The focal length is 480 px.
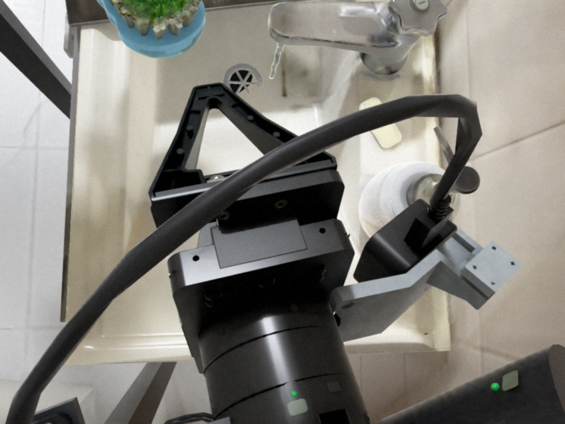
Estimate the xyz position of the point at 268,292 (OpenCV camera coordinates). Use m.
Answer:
(-0.005, 0.030, 0.178)

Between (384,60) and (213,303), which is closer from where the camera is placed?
(213,303)

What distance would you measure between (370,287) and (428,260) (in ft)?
0.10

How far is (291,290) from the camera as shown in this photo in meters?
0.18

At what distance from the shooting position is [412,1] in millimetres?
391

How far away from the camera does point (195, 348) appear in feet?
0.67

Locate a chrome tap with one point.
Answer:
(363, 26)

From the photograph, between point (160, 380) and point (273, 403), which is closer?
point (273, 403)

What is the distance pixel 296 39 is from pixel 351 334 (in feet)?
0.93

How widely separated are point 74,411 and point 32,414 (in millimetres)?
347

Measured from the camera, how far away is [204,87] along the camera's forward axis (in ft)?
0.72

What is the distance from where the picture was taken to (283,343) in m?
0.17

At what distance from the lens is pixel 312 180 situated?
16.6cm

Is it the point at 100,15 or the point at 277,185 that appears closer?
the point at 277,185

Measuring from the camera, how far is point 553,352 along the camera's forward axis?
4.73 inches

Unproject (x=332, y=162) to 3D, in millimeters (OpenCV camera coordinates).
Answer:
(18, -18, 172)

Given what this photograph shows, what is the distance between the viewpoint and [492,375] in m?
0.13

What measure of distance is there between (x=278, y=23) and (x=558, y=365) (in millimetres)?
362
